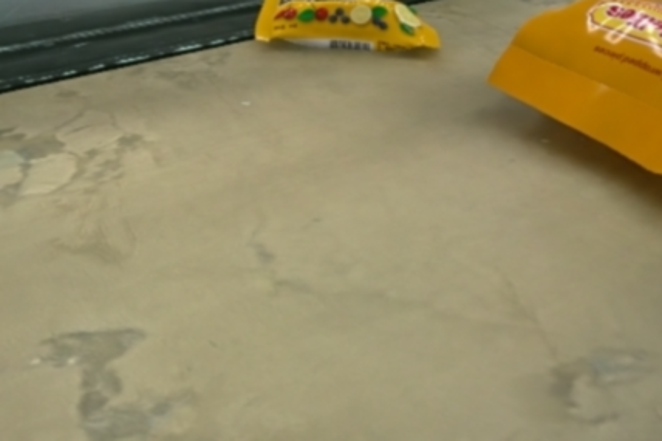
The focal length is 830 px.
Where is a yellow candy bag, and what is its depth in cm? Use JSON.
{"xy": [373, 34], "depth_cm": 57.1}
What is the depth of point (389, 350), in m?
0.280
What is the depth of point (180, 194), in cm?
38.0
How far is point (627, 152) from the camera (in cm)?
38.1
